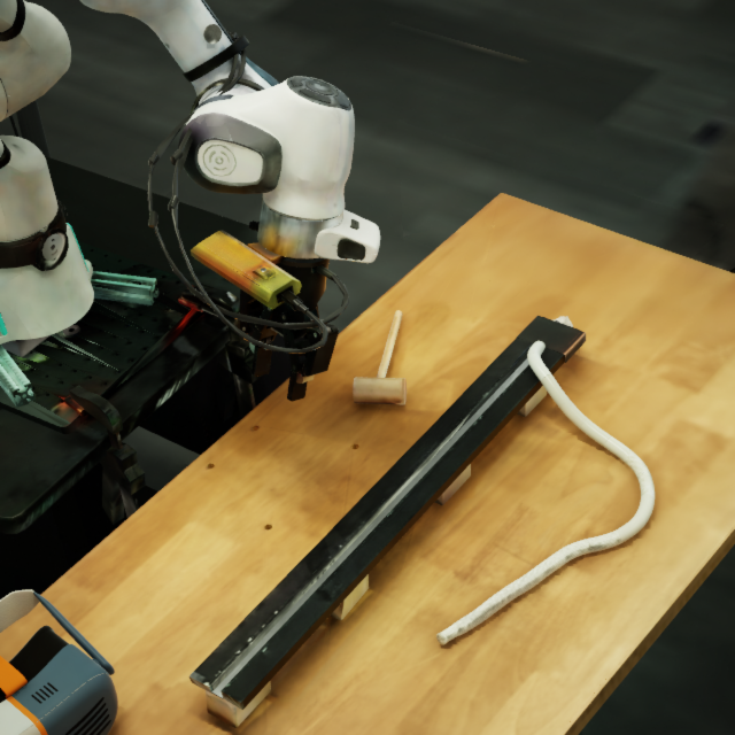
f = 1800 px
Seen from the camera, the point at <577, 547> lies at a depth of 6.5 ft.
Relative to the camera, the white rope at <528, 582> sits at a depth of 6.4 ft.
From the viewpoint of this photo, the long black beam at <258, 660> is 6.1 ft away.
